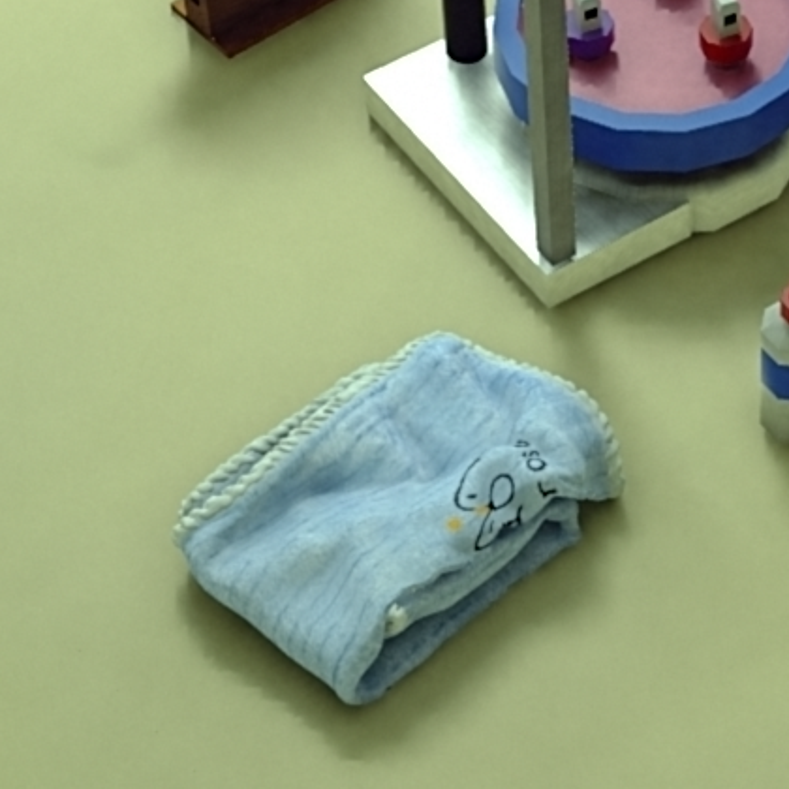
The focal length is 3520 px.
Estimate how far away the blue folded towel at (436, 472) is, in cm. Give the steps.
Actual size ≈ 17.6 cm
Edge pixels: (248, 621), (559, 377)
Size in pixels = √((559 − 248)² + (621 − 377)²) = 395 px
Depth = focal length × actual size / size in pixels = 3520 × 17.6 / 395 = 156.8 cm
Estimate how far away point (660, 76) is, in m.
1.675
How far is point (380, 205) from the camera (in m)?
1.710
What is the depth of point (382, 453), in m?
1.544
